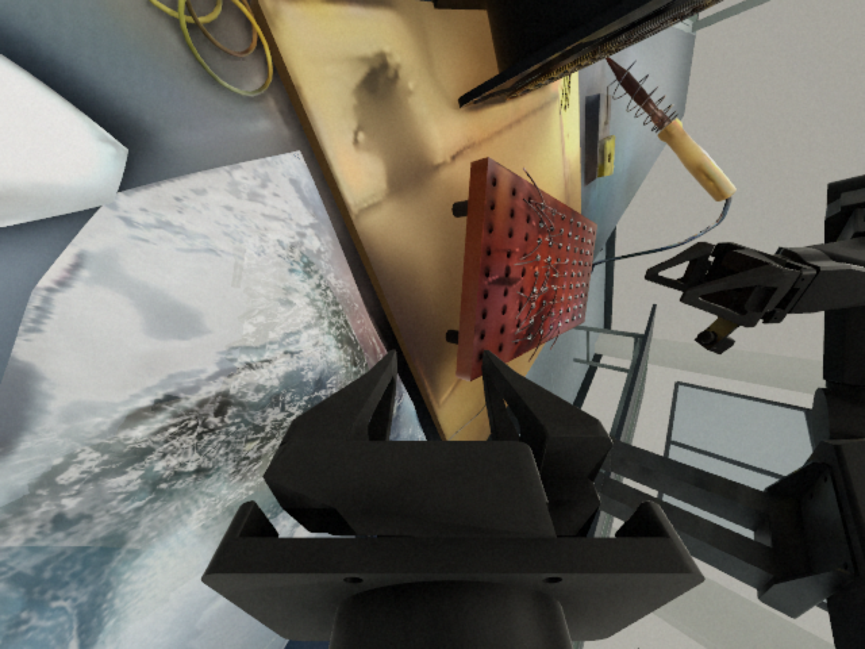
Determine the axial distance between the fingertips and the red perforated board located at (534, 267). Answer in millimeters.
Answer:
122 millimeters.
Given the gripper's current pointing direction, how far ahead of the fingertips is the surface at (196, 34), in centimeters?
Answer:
3.2 centimeters.
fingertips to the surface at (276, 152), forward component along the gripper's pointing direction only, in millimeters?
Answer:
37 millimeters.
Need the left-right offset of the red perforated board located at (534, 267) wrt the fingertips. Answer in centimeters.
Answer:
Right 9.1 centimeters.
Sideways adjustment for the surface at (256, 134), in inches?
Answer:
Left 3.3 inches.
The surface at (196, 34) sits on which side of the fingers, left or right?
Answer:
Left.
